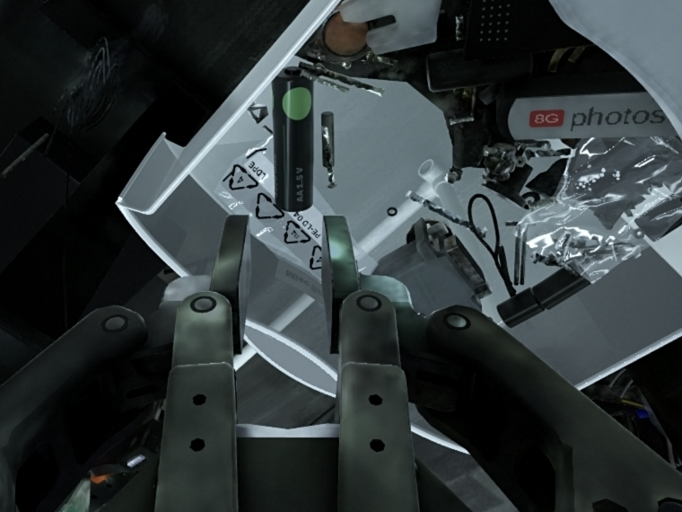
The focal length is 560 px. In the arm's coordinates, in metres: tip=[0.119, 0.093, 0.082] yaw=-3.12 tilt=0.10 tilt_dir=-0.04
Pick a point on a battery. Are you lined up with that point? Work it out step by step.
Battery: at (292, 157)
Spot straight below the gripper: (294, 194)
Error right in the image ≈ -0.001 m
Error up in the image ≈ 0.014 m
Image right, in the arm's axes = (cos(yaw), sin(yaw)) = (cos(-3.12), sin(-3.12)) = (-1.000, -0.022)
Image up, in the arm's axes = (-sin(yaw), cos(yaw)) = (0.022, -1.000)
Move = error right * image right + error up * image up = -0.001 * (-1.000, -0.022) + 0.014 * (0.022, -1.000) = (0.001, -0.014) m
Target = tip + move = (0.119, 0.093) + (0.001, -0.014) = (0.120, 0.079) m
Length of the move = sqrt(0.001^2 + (-0.014)^2) = 0.014 m
Lined up (within 0.02 m)? 0.014 < 0.02, so yes
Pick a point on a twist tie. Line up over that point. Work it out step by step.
Twist tie: at (497, 251)
Spot straight below the gripper: (294, 194)
Error right in the image ≈ 0.075 m
Error up in the image ≈ -0.026 m
Image right, in the arm's axes = (cos(yaw), sin(yaw)) = (cos(-3.12), sin(-3.12)) = (-1.000, -0.022)
Image up, in the arm's axes = (-sin(yaw), cos(yaw)) = (0.022, -1.000)
Move = error right * image right + error up * image up = 0.075 * (-1.000, -0.022) + (-0.026) * (0.022, -1.000) = (-0.076, 0.024) m
Target = tip + move = (0.119, 0.093) + (-0.076, 0.024) = (0.043, 0.117) m
Length of the move = sqrt((-0.076)^2 + 0.024^2) = 0.080 m
Lined up before the move (within 0.02 m)? 0.080 >= 0.02, so no
